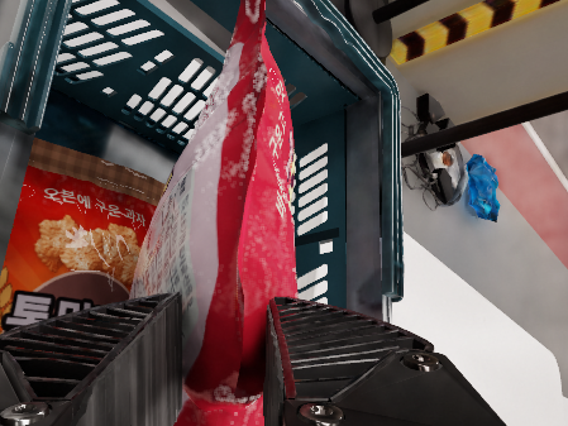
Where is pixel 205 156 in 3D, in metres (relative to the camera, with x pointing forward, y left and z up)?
(0.155, 0.021, 0.015)

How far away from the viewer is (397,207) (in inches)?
11.55

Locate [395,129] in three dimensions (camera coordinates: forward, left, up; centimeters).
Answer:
(30.9, -5.9, 4.4)

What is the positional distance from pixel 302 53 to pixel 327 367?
232 mm

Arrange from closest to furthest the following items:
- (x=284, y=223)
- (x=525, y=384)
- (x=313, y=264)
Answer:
(x=284, y=223) → (x=313, y=264) → (x=525, y=384)

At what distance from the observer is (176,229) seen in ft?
0.476

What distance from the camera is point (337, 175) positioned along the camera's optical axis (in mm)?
321

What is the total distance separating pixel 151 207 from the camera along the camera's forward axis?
1.040ft

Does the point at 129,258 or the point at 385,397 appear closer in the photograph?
the point at 385,397

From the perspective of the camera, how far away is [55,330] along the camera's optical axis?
0.100 m

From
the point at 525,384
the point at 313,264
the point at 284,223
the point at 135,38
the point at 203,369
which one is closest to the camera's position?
the point at 203,369

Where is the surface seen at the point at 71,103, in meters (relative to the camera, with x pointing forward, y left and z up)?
(0.339, 0.126, 0.065)

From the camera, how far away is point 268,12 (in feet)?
0.862

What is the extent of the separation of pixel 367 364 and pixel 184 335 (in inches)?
2.09

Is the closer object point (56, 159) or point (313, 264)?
point (56, 159)

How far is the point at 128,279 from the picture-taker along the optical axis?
0.282 meters

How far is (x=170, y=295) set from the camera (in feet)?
0.412

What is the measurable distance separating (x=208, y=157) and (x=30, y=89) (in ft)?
0.156

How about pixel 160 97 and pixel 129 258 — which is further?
pixel 160 97

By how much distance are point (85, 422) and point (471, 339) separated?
0.735 m

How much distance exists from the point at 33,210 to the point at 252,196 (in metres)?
0.155

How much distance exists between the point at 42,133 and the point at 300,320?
26.3 centimetres

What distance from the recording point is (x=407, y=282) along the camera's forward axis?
0.640m
